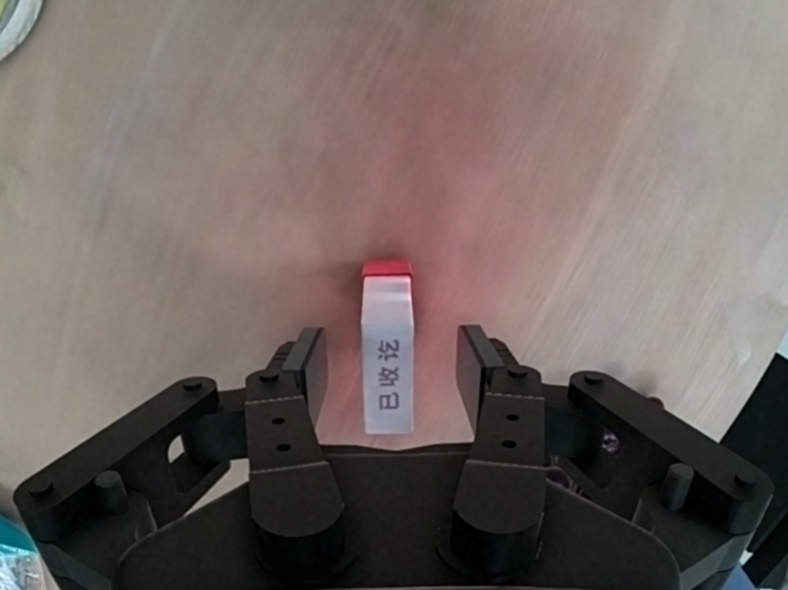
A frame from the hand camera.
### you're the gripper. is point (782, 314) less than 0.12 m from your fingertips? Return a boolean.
false

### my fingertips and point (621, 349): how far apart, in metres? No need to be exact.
That's about 0.11 m.

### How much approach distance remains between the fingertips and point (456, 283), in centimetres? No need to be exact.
Approximately 4 cm.

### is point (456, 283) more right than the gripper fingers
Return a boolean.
true

